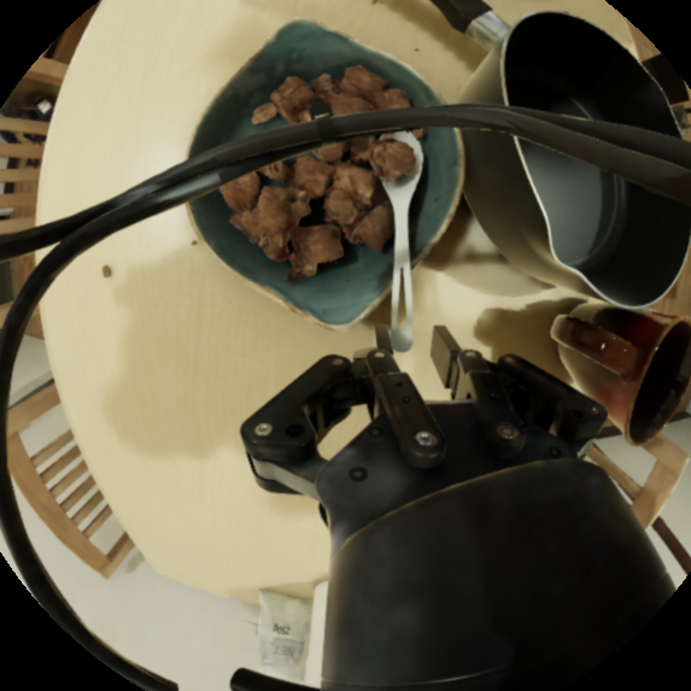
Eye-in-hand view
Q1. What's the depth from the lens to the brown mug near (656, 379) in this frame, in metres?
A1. The depth is 0.142 metres.

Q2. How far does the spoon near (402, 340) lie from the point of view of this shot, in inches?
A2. It's about 6.5 inches away.

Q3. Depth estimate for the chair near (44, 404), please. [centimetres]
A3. Close to 31.8 centimetres.

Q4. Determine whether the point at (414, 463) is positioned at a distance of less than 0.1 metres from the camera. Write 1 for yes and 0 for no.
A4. 1

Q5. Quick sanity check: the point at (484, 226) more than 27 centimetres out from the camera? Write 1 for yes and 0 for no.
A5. 0

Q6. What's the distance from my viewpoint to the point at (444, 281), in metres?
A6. Its depth is about 0.202 metres.

